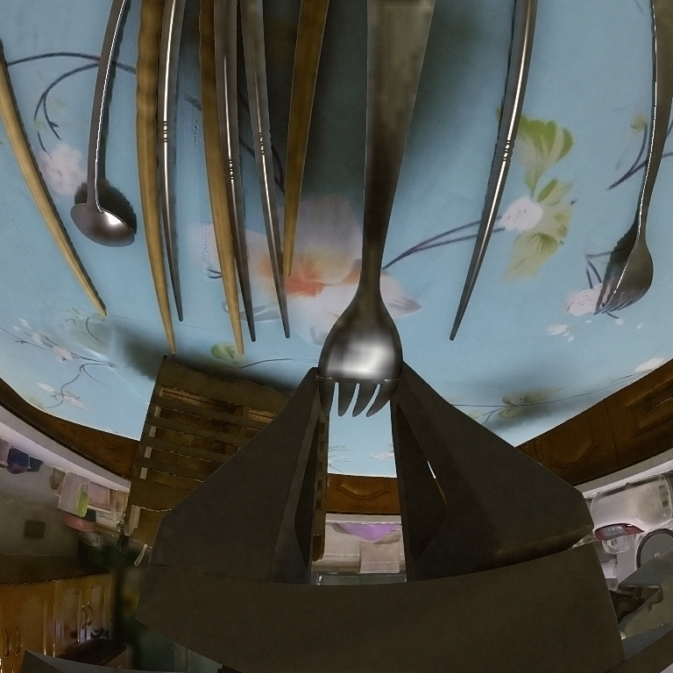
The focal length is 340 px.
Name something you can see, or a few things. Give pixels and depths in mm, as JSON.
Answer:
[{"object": "silver spoon", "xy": [100, 218], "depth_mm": 118}, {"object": "steel chopstick", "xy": [220, 17], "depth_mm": 62}, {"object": "silver fork", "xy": [390, 83], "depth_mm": 50}, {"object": "bamboo chopstick", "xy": [150, 53], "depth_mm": 70}]

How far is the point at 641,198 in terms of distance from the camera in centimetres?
10.3

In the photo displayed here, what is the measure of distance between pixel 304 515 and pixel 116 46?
0.17 meters

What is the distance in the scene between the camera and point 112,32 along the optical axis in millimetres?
60

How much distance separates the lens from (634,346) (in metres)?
0.20

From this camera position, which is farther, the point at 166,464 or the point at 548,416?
the point at 548,416

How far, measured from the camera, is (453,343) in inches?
8.36

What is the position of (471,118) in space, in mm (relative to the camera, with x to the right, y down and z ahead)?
(47, -75, 96)

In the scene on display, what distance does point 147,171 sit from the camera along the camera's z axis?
0.11 metres

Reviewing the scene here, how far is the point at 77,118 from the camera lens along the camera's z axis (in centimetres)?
9.0

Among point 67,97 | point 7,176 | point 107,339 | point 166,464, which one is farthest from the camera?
point 107,339

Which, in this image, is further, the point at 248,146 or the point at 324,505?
the point at 324,505

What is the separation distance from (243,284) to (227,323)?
49 mm

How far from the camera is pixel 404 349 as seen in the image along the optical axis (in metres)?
0.22

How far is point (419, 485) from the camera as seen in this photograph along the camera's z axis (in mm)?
91

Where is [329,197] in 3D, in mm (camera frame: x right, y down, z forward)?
(-3, -56, 130)

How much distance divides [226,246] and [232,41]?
0.291 feet

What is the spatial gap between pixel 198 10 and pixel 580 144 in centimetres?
14.3
